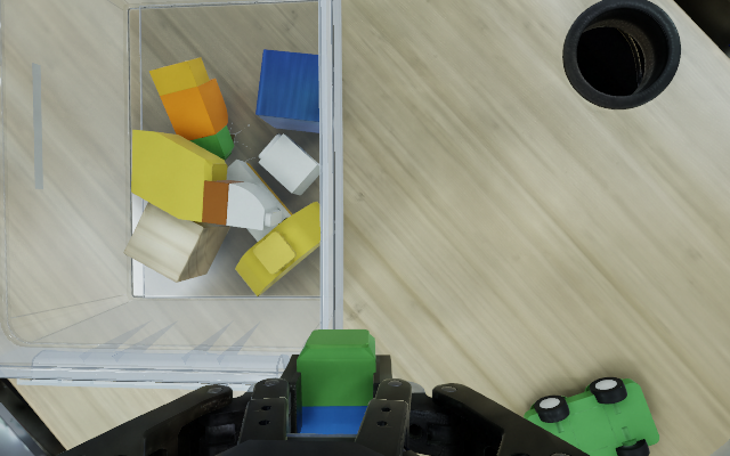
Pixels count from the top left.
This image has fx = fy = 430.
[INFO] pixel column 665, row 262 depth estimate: 14 inches
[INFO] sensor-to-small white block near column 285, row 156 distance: 14 inches
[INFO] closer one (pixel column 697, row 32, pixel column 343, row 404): Pixel column 343, row 404
